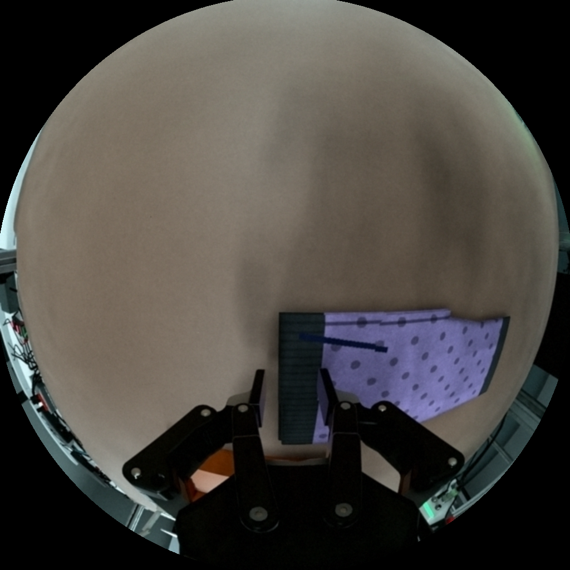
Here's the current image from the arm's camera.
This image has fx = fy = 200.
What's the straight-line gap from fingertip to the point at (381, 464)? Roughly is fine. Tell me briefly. Around 25 cm to the point at (381, 464).
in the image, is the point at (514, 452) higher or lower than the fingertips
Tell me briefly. The point at (514, 452) is lower in the image.
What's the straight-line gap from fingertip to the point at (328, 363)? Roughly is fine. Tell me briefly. Around 3 cm to the point at (328, 363).
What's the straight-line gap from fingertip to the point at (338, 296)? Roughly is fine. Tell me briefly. Around 7 cm to the point at (338, 296).
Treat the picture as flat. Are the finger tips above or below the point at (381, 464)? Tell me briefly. The finger tips appear above the point at (381, 464) in the picture.
